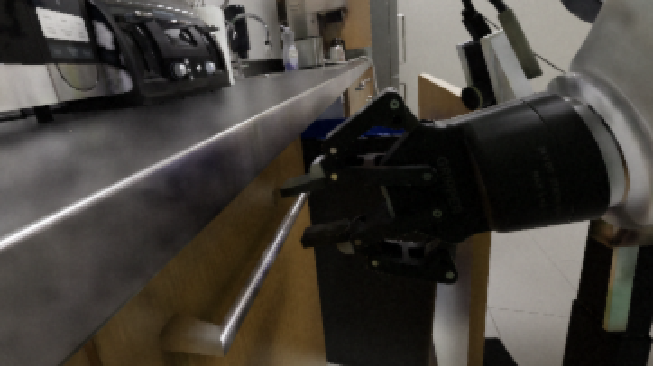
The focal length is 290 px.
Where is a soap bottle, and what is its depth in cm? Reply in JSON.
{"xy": [293, 65], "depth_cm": 180.1}
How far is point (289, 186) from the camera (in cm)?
21.5
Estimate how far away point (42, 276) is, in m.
0.067
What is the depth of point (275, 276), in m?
0.281
